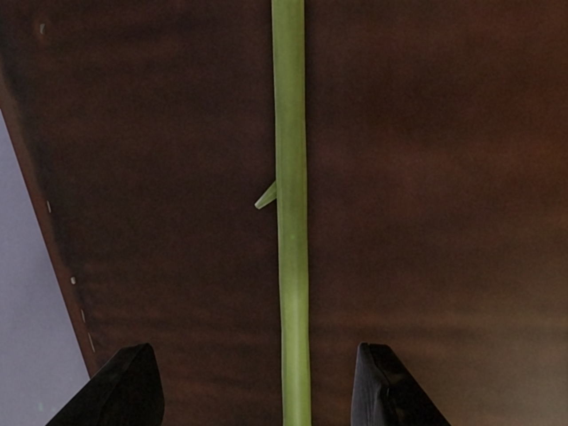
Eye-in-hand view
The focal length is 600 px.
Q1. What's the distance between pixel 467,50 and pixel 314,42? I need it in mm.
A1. About 29 millimetres, straight-line.

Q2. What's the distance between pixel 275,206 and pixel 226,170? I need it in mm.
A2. About 14 millimetres, straight-line.

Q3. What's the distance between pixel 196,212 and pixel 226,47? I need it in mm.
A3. About 41 millimetres, straight-line.

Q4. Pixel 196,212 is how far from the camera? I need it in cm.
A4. Pixel 196,212 sits about 14.5 centimetres away.

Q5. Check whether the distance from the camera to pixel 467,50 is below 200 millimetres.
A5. yep

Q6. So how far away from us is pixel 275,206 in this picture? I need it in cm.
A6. That's 13.4 centimetres.

